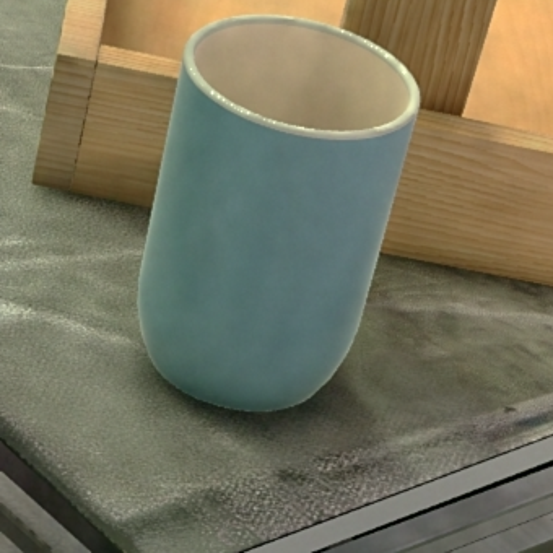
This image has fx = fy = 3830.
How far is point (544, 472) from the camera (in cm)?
124.4
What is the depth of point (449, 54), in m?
1.299
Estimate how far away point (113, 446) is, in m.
1.182
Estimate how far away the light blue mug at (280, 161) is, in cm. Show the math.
Real size ≈ 12.6 cm
Endpoints: (219, 406), (315, 21)
Size in the image = √((315 - 219)² + (406 - 21)²) = 397 px
Distance = focal length · real size / size in the image = 3830 · 12.6 / 397 = 121.6 cm
